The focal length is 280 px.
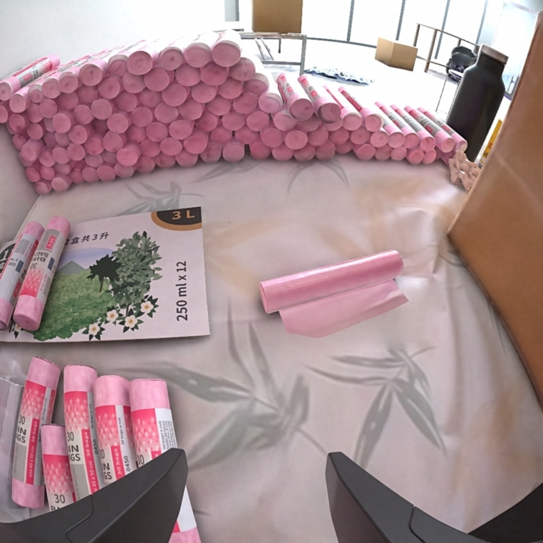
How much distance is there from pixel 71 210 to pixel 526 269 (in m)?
0.50

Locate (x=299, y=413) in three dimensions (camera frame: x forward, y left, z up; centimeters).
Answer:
(17.2, -1.9, -9.6)

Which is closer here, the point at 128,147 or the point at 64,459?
the point at 64,459

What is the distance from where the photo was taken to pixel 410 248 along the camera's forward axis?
0.845 ft

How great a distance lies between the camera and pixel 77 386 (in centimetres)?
14.9

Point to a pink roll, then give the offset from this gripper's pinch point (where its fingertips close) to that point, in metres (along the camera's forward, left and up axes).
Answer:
(146, 425), offset (0.068, 0.071, -0.032)

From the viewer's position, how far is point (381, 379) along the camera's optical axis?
7.32 inches

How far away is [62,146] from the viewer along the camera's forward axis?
259mm

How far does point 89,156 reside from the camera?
0.29 meters

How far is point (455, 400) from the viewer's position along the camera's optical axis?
0.543ft

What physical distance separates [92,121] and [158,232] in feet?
0.57

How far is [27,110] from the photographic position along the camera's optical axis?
20.4cm

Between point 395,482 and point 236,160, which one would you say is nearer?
point 395,482

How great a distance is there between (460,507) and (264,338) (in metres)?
0.21

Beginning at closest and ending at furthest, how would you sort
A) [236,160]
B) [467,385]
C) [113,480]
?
[113,480]
[467,385]
[236,160]

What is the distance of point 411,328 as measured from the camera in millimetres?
210

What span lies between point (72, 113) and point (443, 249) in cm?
43.9

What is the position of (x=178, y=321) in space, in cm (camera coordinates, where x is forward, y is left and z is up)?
(20.5, 7.2, -3.9)

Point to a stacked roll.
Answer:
[154,147]
